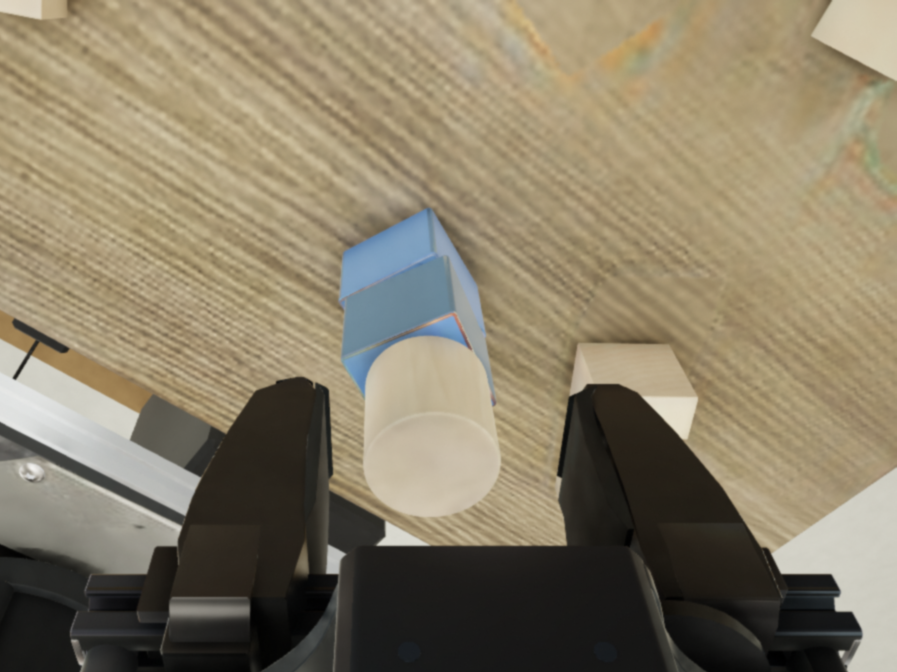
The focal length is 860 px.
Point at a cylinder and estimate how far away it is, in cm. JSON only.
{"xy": [437, 419], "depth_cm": 17.6}
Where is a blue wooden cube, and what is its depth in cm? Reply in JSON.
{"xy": [379, 255], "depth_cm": 23.6}
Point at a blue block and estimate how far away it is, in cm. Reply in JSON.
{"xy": [367, 311], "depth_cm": 21.5}
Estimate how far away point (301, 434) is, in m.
0.128
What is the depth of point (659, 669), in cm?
6.9
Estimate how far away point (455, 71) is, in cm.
22.3
